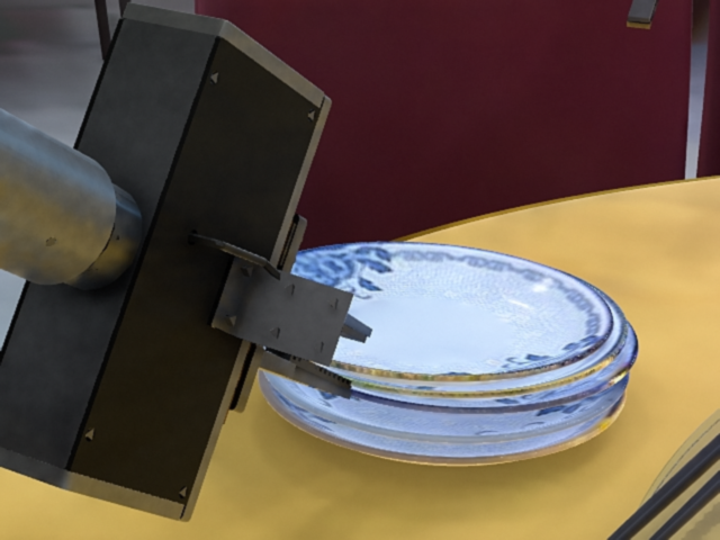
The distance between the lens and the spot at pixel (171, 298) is 614 millimetres.
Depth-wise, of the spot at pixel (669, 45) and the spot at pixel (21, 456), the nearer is the spot at pixel (21, 456).
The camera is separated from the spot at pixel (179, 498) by 644 millimetres.
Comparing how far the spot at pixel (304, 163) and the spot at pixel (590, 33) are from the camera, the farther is the spot at pixel (590, 33).
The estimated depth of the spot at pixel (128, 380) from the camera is 604 millimetres.
